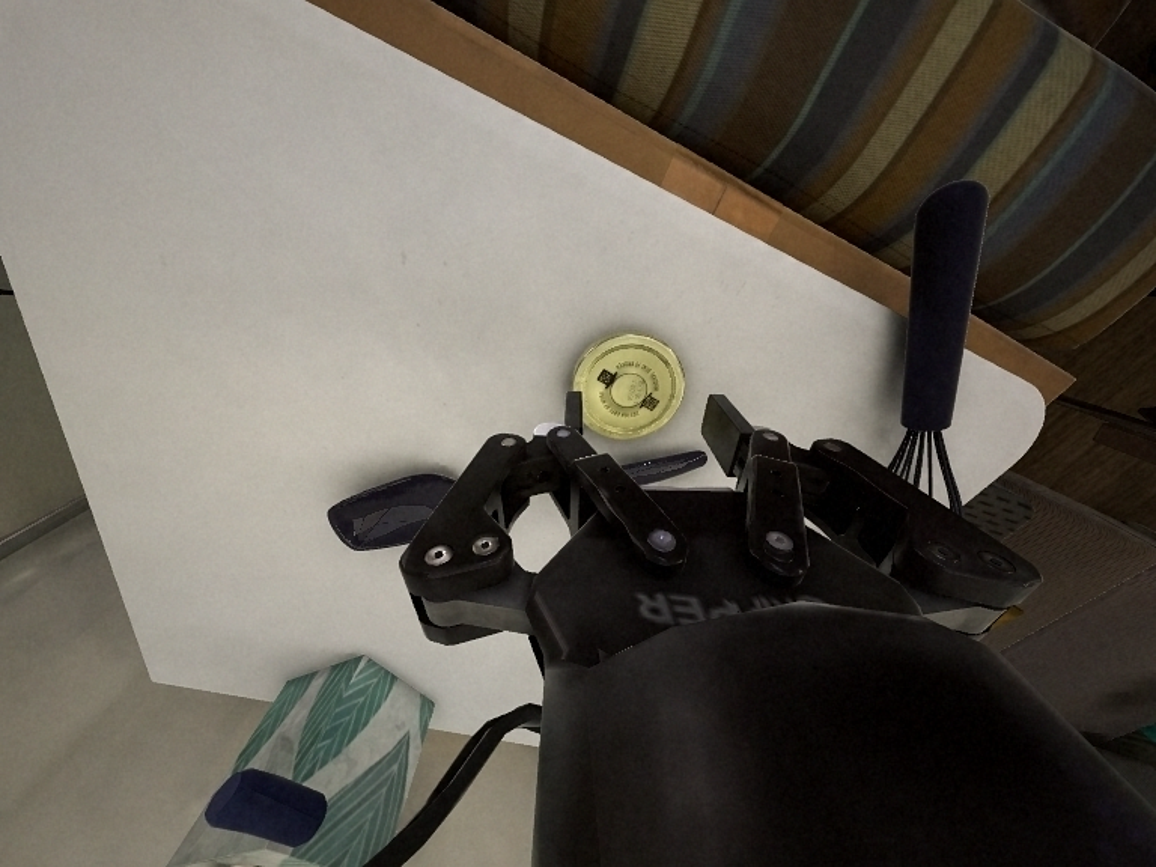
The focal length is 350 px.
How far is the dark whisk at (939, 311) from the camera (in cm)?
17.8
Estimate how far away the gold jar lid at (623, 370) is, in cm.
21.2
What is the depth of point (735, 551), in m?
0.081
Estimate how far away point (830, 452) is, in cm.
11.5
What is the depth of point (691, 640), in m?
0.043
